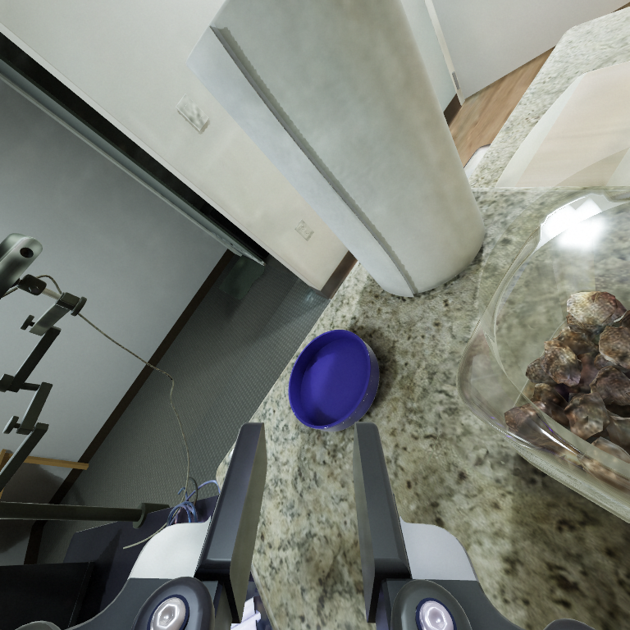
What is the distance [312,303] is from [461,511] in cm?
184.6

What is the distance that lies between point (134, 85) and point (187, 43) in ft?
0.885

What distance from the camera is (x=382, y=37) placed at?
0.581 ft

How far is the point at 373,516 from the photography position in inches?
2.41

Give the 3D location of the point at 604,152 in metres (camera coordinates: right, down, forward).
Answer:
(0.358, -0.201, 0.365)

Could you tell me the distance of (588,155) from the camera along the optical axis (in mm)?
376

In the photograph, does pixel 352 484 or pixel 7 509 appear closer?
pixel 352 484

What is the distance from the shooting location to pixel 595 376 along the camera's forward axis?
0.577ft

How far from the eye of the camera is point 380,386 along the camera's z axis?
0.311 metres

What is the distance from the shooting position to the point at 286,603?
0.268 meters

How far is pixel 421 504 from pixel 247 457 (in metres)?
0.226

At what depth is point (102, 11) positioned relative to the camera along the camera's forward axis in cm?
100.0

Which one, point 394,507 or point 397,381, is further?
point 397,381

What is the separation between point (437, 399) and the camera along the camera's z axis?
0.879ft

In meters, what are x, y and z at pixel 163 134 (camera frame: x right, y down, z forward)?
(-0.614, -0.731, 1.199)

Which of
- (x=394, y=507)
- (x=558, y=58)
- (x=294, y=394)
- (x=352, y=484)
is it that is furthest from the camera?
(x=558, y=58)

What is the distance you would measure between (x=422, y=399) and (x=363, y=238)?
0.160 metres

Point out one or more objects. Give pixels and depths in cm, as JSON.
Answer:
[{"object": "white paper towel roll", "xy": [370, 146], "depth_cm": 20.9}]
